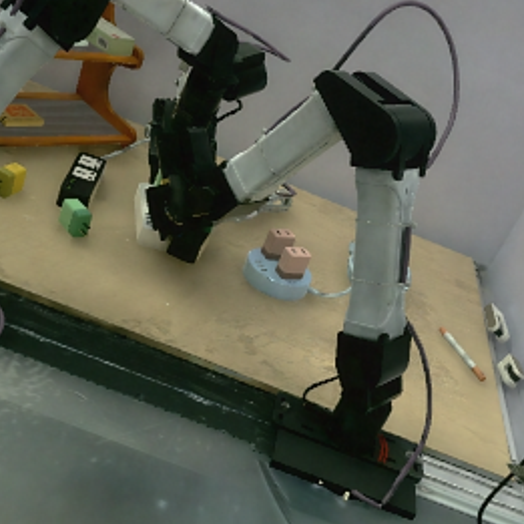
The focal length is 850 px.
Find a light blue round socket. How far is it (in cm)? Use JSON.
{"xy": [253, 272], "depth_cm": 132.4}
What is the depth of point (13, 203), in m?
1.283
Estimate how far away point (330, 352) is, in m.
1.253
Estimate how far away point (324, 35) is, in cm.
158.4
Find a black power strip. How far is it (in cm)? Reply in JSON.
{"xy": [81, 175], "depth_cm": 136.6}
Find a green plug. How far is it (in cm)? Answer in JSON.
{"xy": [75, 215], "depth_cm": 124.3}
